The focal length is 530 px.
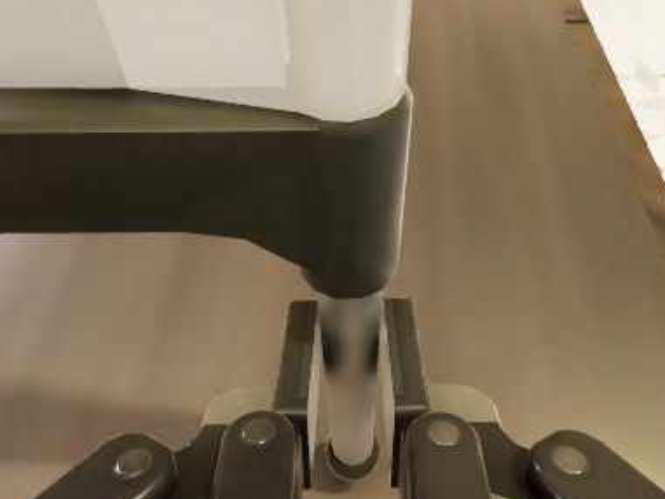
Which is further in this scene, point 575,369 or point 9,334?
point 9,334

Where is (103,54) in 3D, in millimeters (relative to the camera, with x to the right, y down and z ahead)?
(-30, -26, 72)

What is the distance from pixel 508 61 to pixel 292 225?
0.302 m

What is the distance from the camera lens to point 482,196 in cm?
27.1

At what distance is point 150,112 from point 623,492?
8.4 centimetres

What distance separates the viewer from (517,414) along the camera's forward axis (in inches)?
8.05

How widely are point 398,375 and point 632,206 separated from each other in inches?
8.53

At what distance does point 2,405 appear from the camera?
21.8 cm

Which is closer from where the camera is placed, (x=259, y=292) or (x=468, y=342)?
(x=468, y=342)

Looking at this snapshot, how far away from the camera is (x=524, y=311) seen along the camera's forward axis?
23.1cm

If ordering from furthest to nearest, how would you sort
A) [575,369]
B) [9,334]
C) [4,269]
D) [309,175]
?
[4,269] > [9,334] > [575,369] > [309,175]

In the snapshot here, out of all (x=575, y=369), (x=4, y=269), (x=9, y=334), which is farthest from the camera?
(x=4, y=269)

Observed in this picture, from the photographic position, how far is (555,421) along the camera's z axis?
7.96 inches

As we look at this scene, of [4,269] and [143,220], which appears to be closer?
[143,220]

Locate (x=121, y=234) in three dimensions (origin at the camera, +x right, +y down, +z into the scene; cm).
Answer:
(-10.4, -0.7, 26.8)

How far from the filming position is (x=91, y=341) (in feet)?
0.766

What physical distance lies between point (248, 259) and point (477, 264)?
0.108 m

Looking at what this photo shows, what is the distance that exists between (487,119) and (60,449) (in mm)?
264

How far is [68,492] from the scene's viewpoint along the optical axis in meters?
0.078

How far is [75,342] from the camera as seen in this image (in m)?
0.233

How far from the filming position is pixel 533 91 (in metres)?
0.317

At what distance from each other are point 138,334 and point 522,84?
10.18 inches

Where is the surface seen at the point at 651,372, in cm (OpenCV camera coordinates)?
(12.9, 5.0, 21.1)
